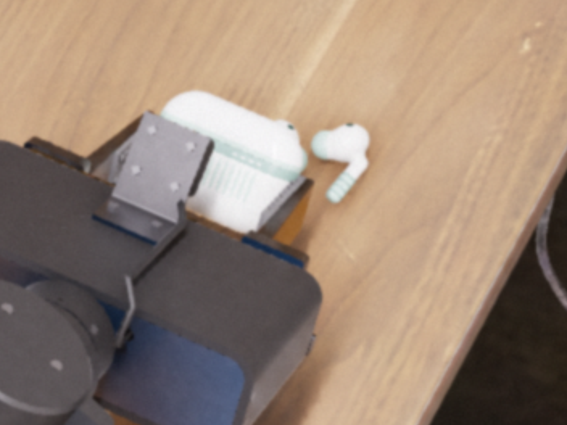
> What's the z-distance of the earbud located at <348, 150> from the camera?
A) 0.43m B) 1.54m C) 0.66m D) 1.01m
B
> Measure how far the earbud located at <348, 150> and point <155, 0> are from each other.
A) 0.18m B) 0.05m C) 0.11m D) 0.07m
C
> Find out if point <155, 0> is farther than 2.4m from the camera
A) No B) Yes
A
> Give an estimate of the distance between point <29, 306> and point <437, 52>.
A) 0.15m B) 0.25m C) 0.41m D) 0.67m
C
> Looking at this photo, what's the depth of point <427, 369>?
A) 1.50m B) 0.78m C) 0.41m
A
